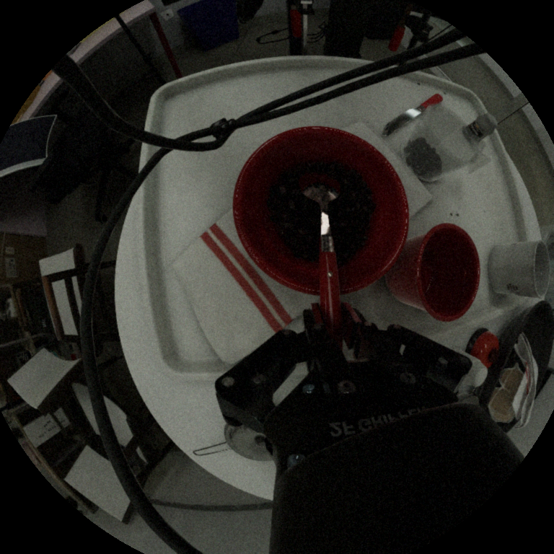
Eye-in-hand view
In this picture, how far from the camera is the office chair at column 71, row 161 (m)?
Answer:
roughly 0.523 metres
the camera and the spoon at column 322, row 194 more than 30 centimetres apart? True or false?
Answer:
false
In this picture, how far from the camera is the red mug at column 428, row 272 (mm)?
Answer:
roughly 223 millimetres
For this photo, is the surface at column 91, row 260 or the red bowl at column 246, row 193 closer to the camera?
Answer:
the surface at column 91, row 260
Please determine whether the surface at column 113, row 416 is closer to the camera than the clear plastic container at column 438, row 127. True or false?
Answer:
false
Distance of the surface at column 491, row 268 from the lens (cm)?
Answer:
roughly 20.7 centimetres
